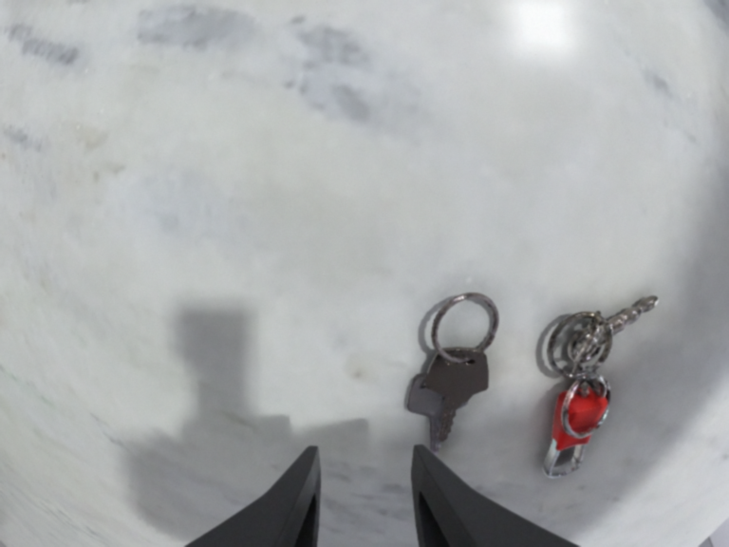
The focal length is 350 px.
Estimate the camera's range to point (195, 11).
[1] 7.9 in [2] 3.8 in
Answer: 2
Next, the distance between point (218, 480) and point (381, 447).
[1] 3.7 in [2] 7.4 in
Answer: 1
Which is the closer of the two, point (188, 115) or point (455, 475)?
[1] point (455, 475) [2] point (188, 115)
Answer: 1
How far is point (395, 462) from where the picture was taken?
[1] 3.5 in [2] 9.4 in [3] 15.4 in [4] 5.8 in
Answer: 4
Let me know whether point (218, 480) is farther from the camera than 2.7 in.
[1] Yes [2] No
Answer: 1
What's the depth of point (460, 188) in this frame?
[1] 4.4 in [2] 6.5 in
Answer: 1
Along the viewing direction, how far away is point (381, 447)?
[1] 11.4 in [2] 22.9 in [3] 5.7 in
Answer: 3
